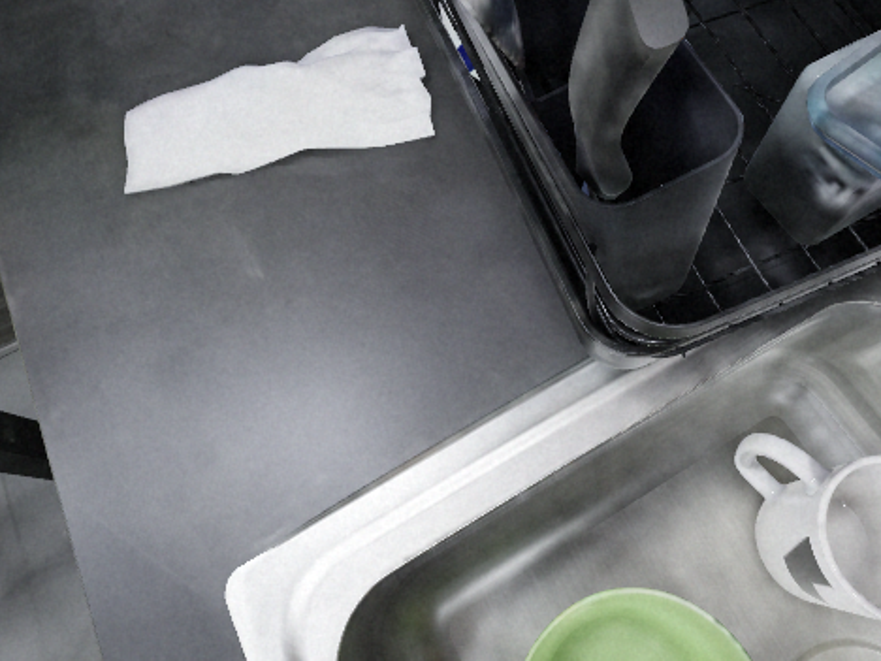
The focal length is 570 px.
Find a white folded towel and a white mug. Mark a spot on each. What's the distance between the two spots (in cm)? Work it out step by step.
White folded towel: pixel (270, 102), depth ~ 37.7 cm
White mug: pixel (829, 526), depth ~ 39.9 cm
Offset in the image plane ~ 47.8 cm
Depth offset = 39.9 - 37.7 = 2.2 cm
Straight-line distance = sqrt(offset in the image plane**2 + depth offset**2) = sqrt(47.8**2 + 2.2**2) = 47.9 cm
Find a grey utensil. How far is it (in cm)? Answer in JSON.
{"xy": [620, 31], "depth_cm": 6.3}
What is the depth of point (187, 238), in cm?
35.2
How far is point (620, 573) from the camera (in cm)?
39.8
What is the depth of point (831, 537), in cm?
39.7
